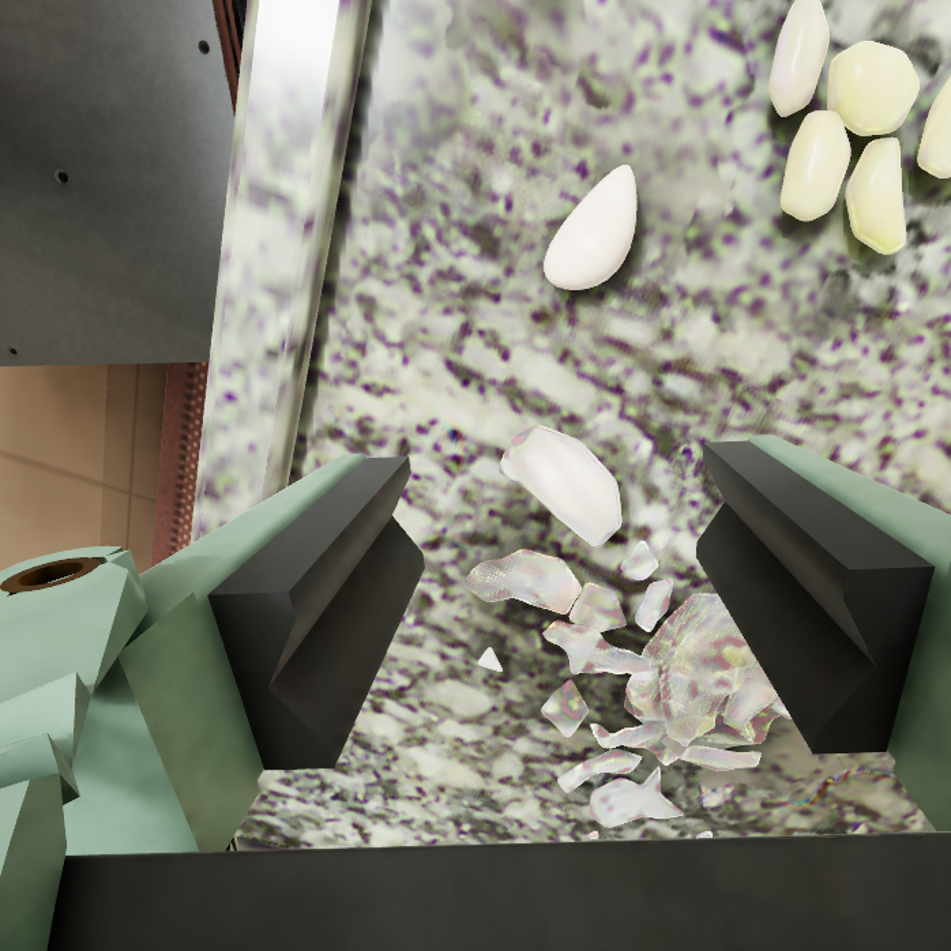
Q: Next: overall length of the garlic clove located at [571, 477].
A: 3.4 cm
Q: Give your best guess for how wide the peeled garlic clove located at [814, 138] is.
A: 1.2 cm
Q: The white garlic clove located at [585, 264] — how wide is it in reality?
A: 1.4 cm
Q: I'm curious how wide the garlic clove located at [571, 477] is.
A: 1.7 cm
